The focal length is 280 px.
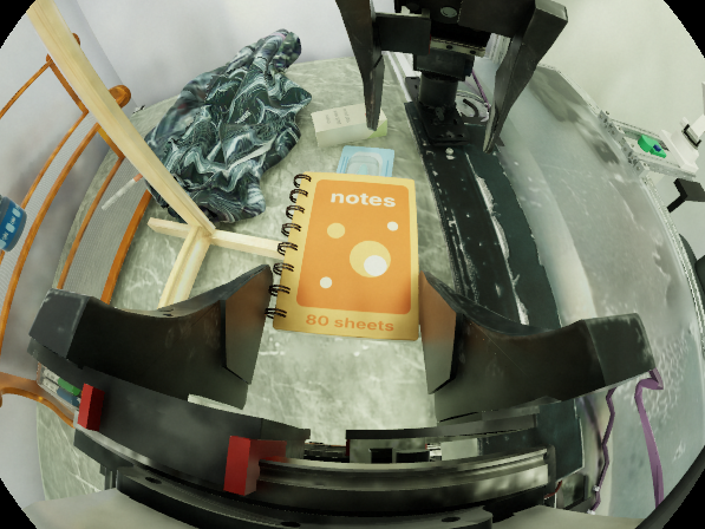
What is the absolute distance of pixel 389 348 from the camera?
270 millimetres

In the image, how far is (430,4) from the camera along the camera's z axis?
5.23 inches

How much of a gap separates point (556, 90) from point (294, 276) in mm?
779

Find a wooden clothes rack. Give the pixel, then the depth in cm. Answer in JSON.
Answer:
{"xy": [200, 227], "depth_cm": 29.3}

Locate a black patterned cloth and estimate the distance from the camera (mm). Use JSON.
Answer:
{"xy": [206, 142], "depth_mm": 356}

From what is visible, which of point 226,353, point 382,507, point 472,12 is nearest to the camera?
point 382,507

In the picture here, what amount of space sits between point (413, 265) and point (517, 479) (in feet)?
0.421

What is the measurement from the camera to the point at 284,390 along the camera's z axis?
0.845 ft

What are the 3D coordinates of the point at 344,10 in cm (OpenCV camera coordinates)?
(-0.5, -15.6, 12.4)

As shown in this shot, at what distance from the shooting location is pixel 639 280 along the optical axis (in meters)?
0.274

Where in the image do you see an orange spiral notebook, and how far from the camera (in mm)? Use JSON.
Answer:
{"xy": [356, 230], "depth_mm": 160}

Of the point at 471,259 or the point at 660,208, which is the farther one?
the point at 660,208

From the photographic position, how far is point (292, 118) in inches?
15.05

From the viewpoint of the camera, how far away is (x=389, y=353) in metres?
0.268

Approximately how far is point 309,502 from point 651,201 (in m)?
0.719

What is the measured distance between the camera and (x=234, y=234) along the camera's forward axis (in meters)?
0.308

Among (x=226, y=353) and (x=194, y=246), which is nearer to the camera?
(x=226, y=353)

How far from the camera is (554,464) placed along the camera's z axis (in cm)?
18.7

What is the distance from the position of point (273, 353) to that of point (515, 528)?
280 millimetres

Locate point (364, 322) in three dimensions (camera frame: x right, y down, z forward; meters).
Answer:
(0.006, 0.029, 0.138)
